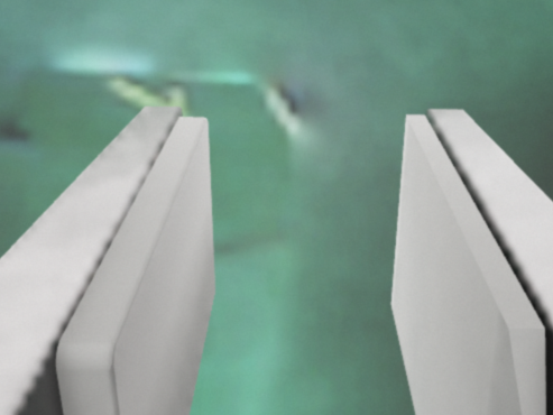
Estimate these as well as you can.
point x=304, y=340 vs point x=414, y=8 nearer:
point x=304, y=340
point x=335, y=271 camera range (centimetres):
76.6
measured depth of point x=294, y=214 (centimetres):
77.6
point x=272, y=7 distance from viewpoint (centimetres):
83.5
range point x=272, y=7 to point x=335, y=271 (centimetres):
34.2
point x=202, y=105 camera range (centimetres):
79.4
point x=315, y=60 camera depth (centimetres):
82.5
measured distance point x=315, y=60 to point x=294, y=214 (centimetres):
20.0
